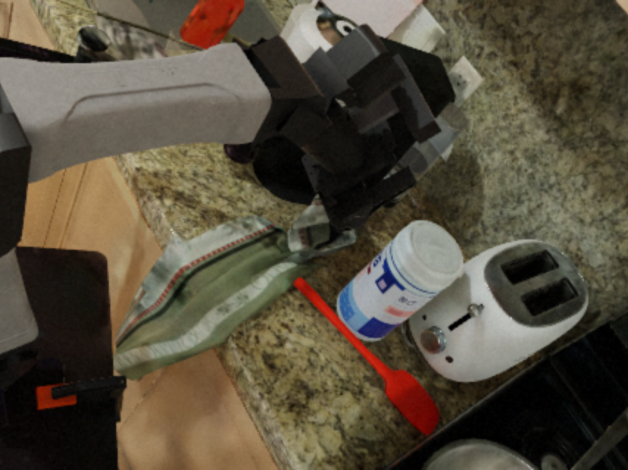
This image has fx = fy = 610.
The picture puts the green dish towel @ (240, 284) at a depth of 0.94 m.
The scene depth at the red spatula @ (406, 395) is 0.97 m.
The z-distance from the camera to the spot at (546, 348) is 1.18 m.
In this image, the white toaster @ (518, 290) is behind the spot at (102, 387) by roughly 0.24 m.
